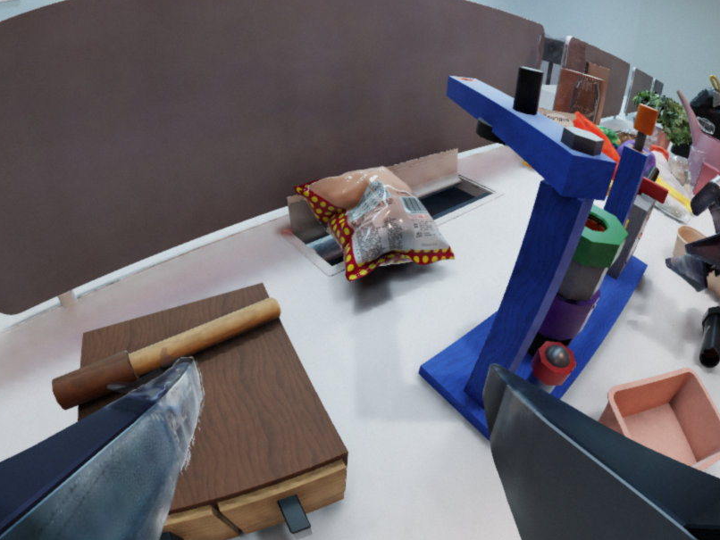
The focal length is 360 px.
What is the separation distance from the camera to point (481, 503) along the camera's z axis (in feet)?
0.732

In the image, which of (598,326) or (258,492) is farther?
(598,326)

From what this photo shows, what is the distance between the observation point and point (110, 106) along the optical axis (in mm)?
283

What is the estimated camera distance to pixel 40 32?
0.190m

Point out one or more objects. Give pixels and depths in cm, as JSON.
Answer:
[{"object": "red-topped cylinder", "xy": [546, 368], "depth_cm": 24.6}]

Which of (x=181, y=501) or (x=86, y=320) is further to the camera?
(x=86, y=320)

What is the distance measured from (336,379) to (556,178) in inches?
9.44

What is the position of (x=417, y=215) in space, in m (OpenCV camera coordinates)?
(0.066, -0.061, 0.406)

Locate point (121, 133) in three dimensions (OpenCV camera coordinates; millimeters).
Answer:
(-250, -145, 307)

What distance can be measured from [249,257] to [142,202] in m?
0.153

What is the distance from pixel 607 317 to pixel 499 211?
271mm

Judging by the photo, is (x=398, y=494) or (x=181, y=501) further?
(x=398, y=494)

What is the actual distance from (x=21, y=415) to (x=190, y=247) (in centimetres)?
31.0

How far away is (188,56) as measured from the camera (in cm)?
31.1

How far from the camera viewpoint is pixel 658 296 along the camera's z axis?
413 millimetres

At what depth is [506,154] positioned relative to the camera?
81.5 centimetres

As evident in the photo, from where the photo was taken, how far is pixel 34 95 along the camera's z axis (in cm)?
21.9

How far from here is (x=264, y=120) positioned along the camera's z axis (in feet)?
1.366
